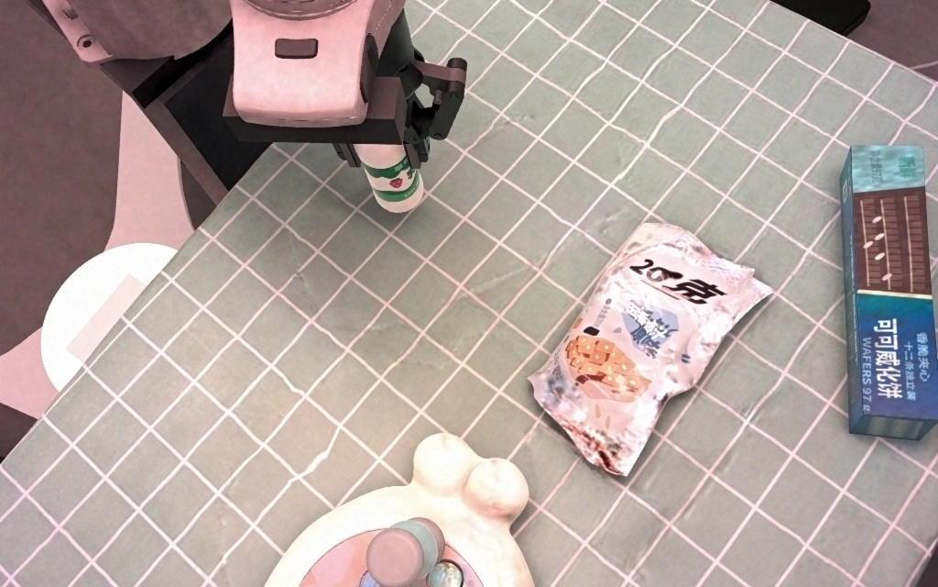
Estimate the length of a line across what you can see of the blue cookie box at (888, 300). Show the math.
Physical size ≈ 21.1 cm
Edge pixels: (883, 145), (894, 438)
Apparent size = √((894 - 883)² + (438 - 145)²) = 293 px
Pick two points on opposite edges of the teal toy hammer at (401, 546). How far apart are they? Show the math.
Physical size ≈ 3.6 cm
Edge pixels: (390, 526), (420, 578)
Apparent size = √((420 - 390)² + (578 - 526)²) = 60 px
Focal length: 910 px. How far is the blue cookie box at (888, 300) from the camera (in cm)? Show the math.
Distance from the camera = focal length × physical size / apparent size = 910 × 21.1 / 293 = 65.5 cm
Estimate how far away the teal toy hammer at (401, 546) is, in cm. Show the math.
Distance from the camera = focal length × physical size / apparent size = 910 × 3.6 / 60 = 54.6 cm
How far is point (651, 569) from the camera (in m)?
0.63
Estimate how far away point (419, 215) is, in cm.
74.6
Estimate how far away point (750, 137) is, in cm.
73.9
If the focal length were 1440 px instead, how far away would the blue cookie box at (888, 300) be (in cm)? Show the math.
Distance from the camera = focal length × physical size / apparent size = 1440 × 21.1 / 293 = 103.7 cm
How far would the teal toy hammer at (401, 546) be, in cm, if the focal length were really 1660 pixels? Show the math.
Distance from the camera = focal length × physical size / apparent size = 1660 × 3.6 / 60 = 99.6 cm
